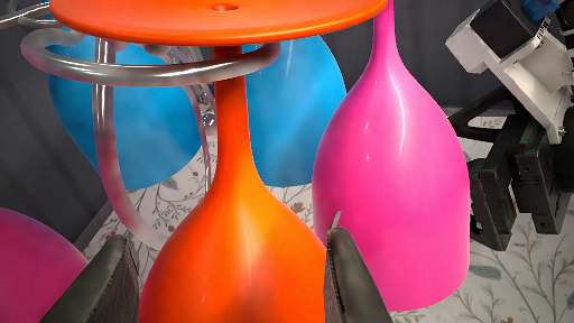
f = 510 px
<question>Between the metal wine glass rack seen at x=51, y=64 and pixel x=325, y=184, what's closest to the camera?</question>
<answer>That's the metal wine glass rack seen at x=51, y=64.</answer>
<question>Between pixel x=8, y=95 and pixel x=202, y=62, what's closest to the camera?</question>
<answer>That's pixel x=202, y=62.</answer>
<question>Between pixel x=140, y=196 and pixel x=0, y=112, what's closest to the camera?</question>
<answer>That's pixel x=0, y=112.</answer>
<question>Between pixel x=512, y=90 and pixel x=242, y=317, what's closest to the camera?</question>
<answer>That's pixel x=242, y=317.</answer>
<question>how far is pixel x=8, y=95 from the metal wine glass rack seen at x=51, y=64 in real life
Give it in mm.</question>
<answer>They're about 490 millimetres apart.</answer>
